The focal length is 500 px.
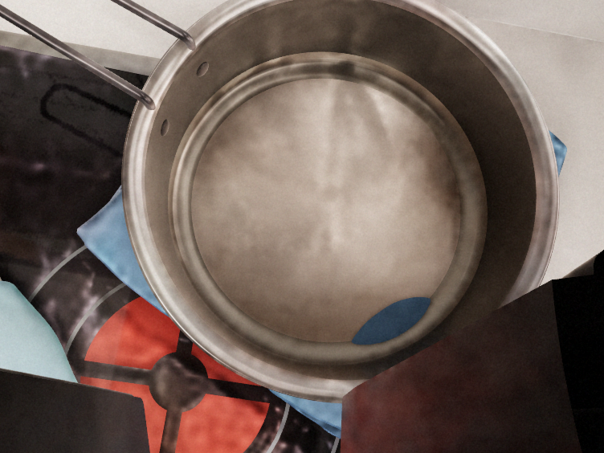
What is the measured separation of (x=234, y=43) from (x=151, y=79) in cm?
2.6

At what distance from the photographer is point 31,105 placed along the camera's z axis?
0.476ft

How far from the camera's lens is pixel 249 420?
13.3cm

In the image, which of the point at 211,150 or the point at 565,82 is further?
the point at 565,82

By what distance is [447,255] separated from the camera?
14.0cm

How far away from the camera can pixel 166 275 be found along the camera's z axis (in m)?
0.104

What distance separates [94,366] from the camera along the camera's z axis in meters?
0.132

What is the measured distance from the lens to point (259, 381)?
0.330 feet

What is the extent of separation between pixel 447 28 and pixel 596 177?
0.078m

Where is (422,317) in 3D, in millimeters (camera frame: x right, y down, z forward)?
(32, 25, 136)

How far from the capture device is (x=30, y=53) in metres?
0.148

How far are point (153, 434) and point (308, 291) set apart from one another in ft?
0.180

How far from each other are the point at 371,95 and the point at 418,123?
1.6cm

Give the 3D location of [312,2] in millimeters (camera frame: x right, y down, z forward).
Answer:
(2, -55, 124)

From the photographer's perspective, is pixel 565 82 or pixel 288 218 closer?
pixel 288 218

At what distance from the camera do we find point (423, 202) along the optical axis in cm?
14.3
